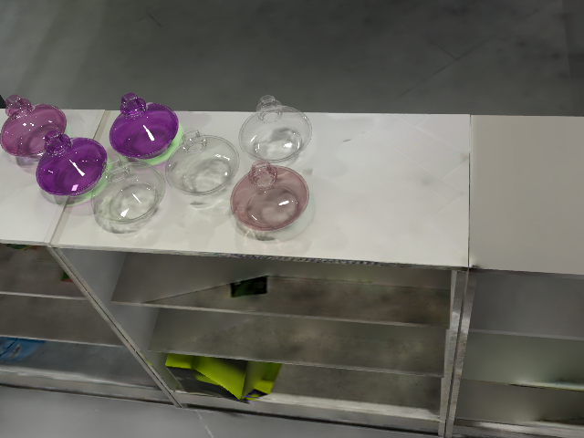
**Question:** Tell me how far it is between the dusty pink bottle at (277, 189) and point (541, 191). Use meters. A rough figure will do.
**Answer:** 0.5 meters

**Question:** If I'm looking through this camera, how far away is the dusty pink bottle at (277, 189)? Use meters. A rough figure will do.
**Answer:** 1.2 meters

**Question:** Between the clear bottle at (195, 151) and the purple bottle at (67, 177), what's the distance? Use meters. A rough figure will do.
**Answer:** 0.3 meters

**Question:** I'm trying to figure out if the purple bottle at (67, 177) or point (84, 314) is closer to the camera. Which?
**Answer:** the purple bottle at (67, 177)

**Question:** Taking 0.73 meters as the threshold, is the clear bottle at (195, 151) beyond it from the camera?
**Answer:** yes

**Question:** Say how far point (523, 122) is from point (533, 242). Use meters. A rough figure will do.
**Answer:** 0.3 meters

